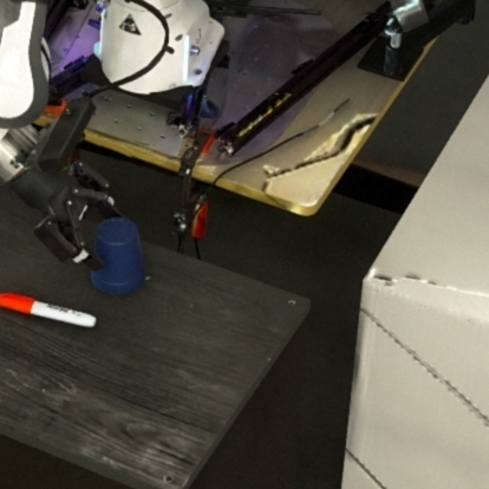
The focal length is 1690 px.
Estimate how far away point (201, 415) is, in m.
2.15
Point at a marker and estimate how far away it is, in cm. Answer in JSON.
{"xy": [37, 311], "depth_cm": 224.8}
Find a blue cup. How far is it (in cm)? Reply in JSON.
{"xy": [125, 278], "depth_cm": 228.3}
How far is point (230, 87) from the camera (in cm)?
265.1
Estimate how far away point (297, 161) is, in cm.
254.9
